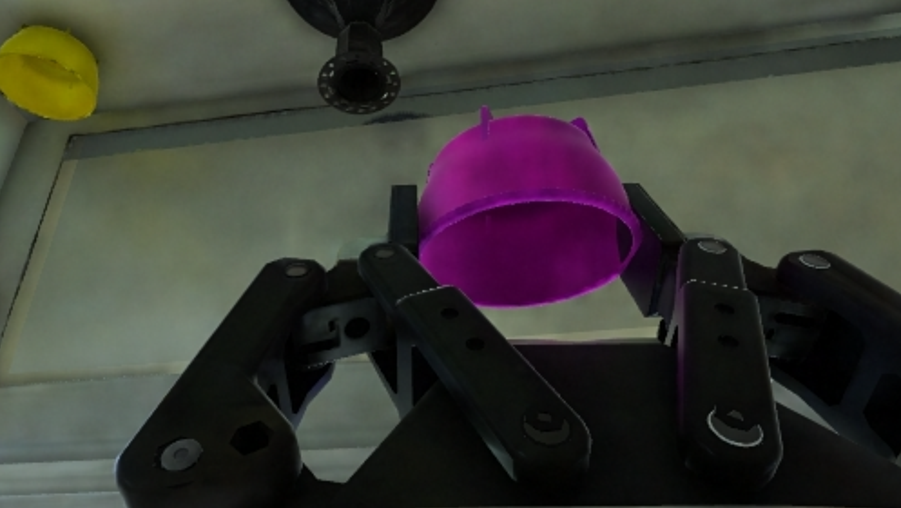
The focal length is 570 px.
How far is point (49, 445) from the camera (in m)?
0.297
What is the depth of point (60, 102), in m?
0.391
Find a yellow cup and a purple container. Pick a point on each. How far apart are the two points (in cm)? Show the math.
Yellow cup: pixel (26, 78), depth ≈ 38.0 cm
Purple container: pixel (555, 231), depth ≈ 17.9 cm
Gap in the image plane ≈ 32.0 cm
Depth gap = 38.0 − 17.9 = 20.1 cm
Straight-line distance = √(gap in the image plane² + depth gap²) = √(32.0² + 20.1²) = 37.8 cm
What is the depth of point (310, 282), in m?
0.114
